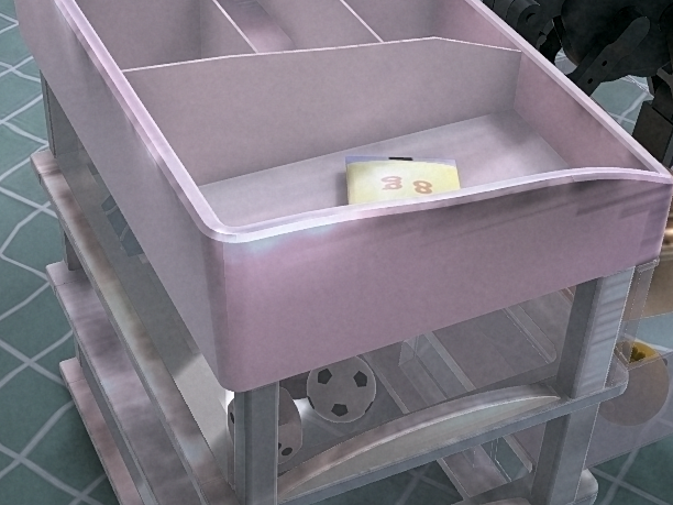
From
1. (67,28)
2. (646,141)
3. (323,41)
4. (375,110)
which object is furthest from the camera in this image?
(646,141)

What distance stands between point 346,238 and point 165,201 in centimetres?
5.2

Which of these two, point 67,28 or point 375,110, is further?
point 375,110

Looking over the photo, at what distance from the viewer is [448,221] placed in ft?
1.117

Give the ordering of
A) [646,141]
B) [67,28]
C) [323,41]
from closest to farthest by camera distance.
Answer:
[67,28] → [323,41] → [646,141]

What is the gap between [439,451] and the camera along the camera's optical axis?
0.410m

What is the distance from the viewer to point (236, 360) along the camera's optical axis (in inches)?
13.25

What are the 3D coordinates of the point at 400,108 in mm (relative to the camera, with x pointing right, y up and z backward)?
(23, 51, -435)

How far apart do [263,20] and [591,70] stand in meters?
0.134

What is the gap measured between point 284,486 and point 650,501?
0.237 meters

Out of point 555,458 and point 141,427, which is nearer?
point 555,458

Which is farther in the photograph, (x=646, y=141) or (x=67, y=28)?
(x=646, y=141)

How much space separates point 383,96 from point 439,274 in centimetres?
9.8

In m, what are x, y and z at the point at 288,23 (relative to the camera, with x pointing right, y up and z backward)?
(-0.019, 0.091, -0.490)

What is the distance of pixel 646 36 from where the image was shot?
50.4cm

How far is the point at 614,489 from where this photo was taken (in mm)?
564

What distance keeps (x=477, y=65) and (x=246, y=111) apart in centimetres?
8.9

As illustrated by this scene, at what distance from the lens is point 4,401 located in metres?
0.591

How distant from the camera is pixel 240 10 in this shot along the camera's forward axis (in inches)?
20.00

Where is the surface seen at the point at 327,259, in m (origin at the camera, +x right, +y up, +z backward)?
(-0.002, -0.002, -0.328)

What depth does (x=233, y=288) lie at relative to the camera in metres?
0.320

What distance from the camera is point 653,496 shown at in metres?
0.561

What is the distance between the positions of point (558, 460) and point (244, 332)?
0.167 m
